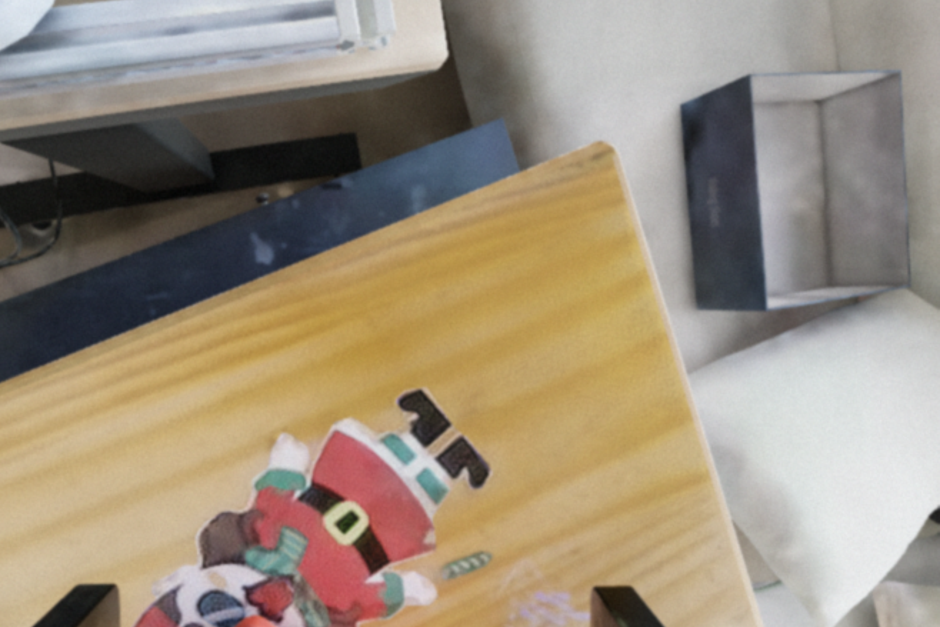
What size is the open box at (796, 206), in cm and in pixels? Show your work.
Actual size: about 32.1 cm
Opposite edges: (789, 72), (802, 305)
Apparent size = sqrt((802 - 789)^2 + (305 - 72)^2) = 233 px
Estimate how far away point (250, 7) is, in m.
0.361
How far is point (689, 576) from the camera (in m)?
0.243
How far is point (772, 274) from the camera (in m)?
0.898
